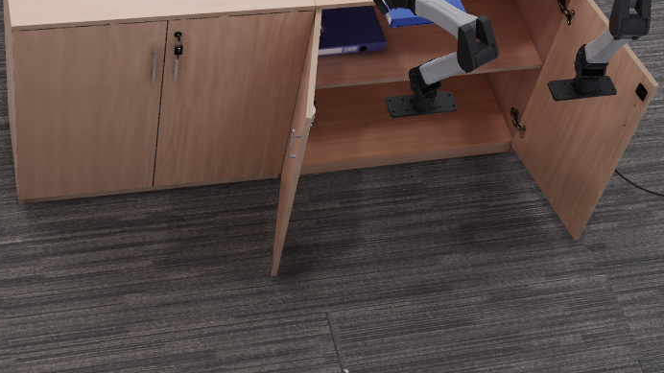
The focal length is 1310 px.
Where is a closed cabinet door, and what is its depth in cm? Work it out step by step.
Position in the image: (101, 147)
Endpoints: (15, 112), (160, 107)
Span in the image = √((160 − 15)² + (112 − 107)²) = 145 px
Physical span ≈ 44.5 cm
Distance = focal length × physical span ÷ span in the image = 1310 × 44.5 ÷ 145 = 402.0 cm
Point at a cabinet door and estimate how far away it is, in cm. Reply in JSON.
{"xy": [293, 168], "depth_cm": 390.9}
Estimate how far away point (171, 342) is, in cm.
412.2
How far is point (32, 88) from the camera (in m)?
3.92
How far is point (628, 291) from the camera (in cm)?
449.0
